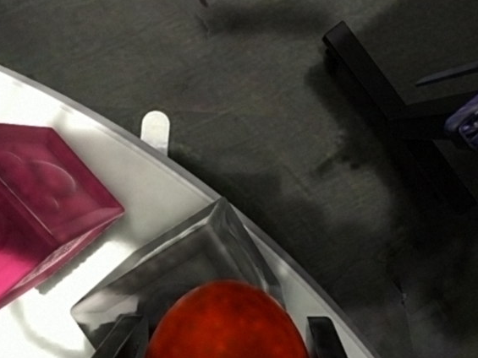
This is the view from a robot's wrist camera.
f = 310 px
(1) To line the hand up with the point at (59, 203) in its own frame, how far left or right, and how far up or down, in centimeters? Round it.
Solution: 7 to the left, 4 up
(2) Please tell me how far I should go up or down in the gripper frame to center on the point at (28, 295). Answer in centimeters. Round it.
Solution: 2 down
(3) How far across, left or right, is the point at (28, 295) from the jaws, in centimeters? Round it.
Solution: 10 to the left
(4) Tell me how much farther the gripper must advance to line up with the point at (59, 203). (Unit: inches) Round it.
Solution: 1
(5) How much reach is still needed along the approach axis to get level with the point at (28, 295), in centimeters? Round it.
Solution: 6
